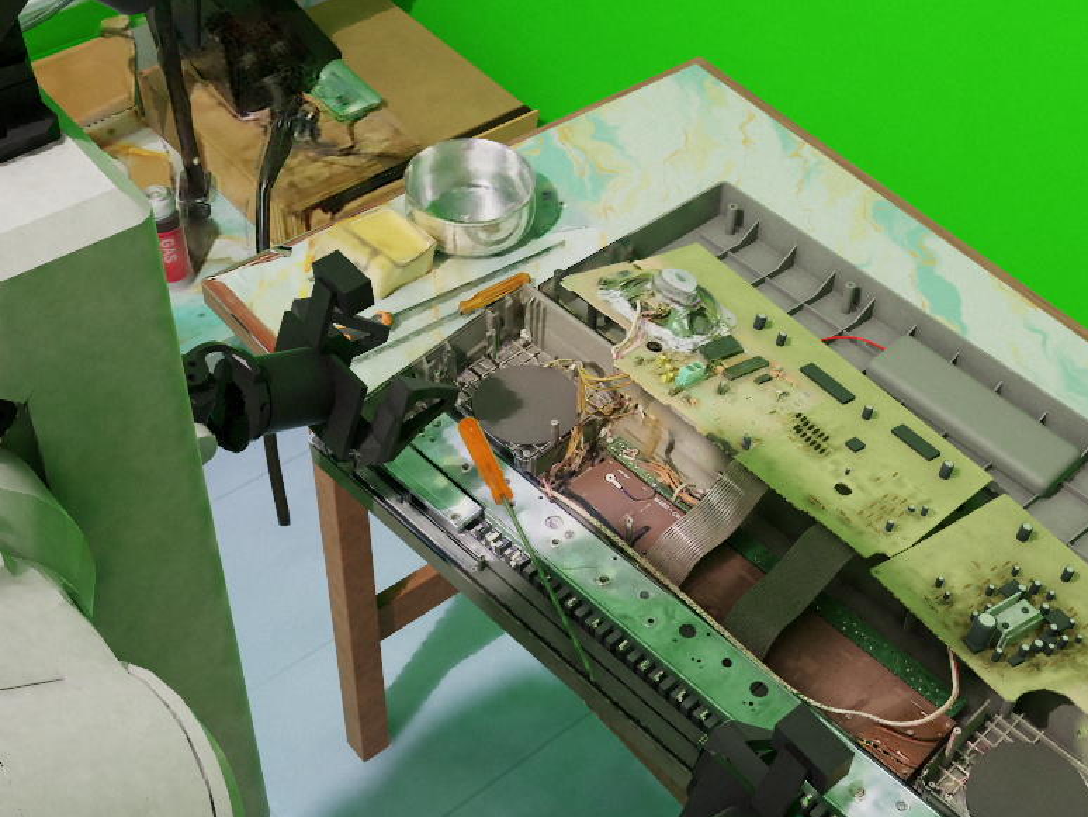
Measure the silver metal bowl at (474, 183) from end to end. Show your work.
True size ≈ 12.3 cm
Edge pixels: (404, 196), (535, 196)
Size in the image = 535 − 404 = 131 px
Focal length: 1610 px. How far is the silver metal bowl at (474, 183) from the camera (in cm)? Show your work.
Distance from the camera = focal length × true size / size in the image = 1610 × 12.3 / 131 = 151.2 cm
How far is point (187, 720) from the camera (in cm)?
50.7
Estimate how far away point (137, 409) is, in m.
0.598
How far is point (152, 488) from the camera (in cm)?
62.9
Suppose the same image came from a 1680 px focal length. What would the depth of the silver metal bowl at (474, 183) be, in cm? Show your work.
Distance from the camera = focal length × true size / size in the image = 1680 × 12.3 / 131 = 157.7 cm
